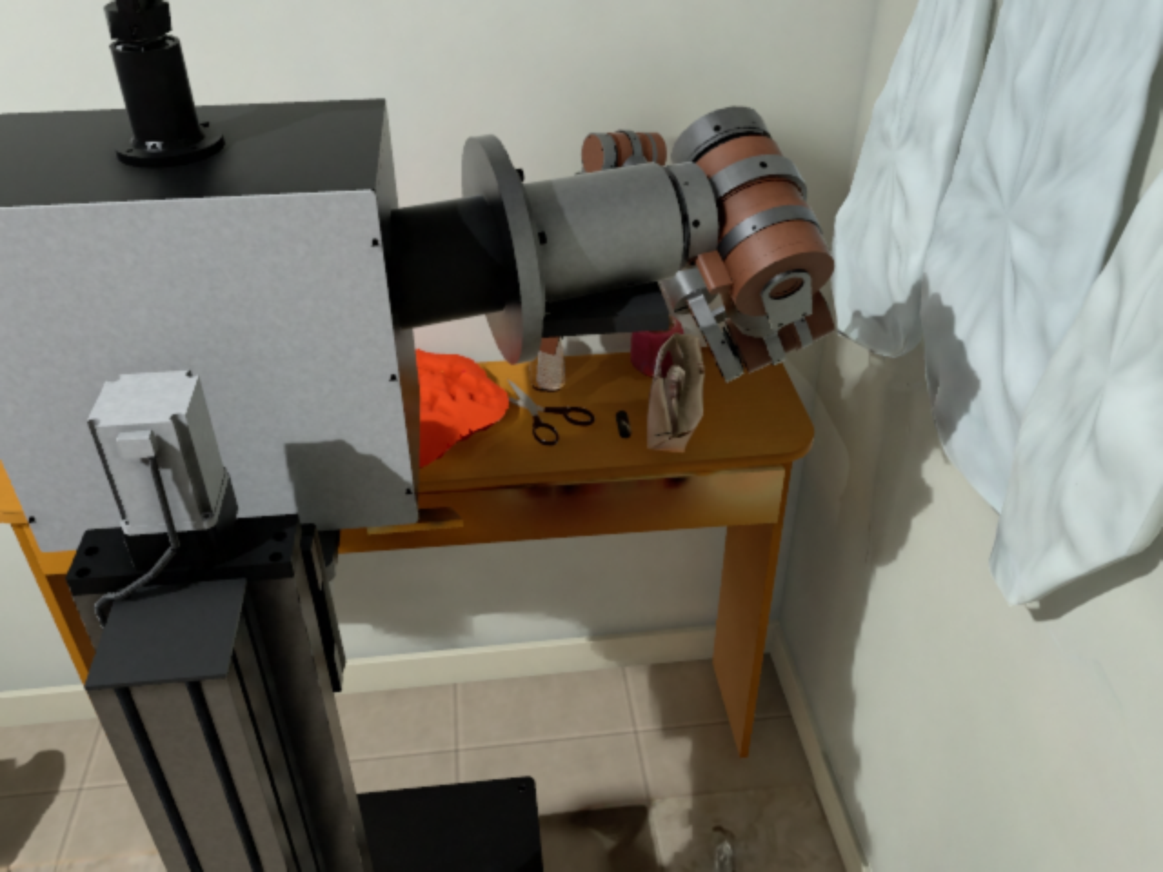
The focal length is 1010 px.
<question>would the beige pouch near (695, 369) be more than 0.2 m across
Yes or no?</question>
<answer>No.</answer>
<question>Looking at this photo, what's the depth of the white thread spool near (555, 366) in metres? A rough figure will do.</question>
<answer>1.5 m from the camera.</answer>
